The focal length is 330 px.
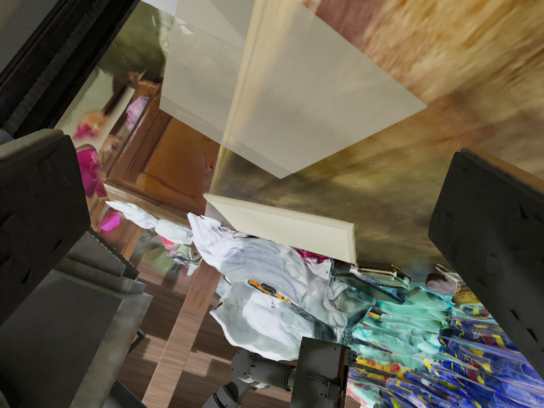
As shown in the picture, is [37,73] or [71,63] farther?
[71,63]

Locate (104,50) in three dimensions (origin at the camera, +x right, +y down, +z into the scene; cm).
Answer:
(-29.8, -27.4, 58.1)

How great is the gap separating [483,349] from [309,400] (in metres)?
0.35

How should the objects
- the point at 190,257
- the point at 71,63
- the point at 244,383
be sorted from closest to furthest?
the point at 71,63
the point at 244,383
the point at 190,257

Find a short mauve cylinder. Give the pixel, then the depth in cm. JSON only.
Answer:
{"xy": [449, 283], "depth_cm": 61.5}

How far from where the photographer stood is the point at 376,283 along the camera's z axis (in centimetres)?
76.0

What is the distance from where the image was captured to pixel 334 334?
87.7cm

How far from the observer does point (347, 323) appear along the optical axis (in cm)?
87.3

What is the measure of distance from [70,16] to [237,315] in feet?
2.74

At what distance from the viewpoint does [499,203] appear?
61mm

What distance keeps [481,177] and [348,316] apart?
868 millimetres

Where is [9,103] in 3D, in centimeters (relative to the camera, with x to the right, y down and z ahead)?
(-37.7, -14.5, 46.7)

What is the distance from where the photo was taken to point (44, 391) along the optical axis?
271mm

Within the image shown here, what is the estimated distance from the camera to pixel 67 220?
0.236 feet

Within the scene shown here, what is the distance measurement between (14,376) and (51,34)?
1.367ft

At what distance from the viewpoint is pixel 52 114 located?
0.52m

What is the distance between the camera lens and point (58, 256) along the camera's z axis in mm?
69

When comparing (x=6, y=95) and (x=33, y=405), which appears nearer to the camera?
(x=33, y=405)
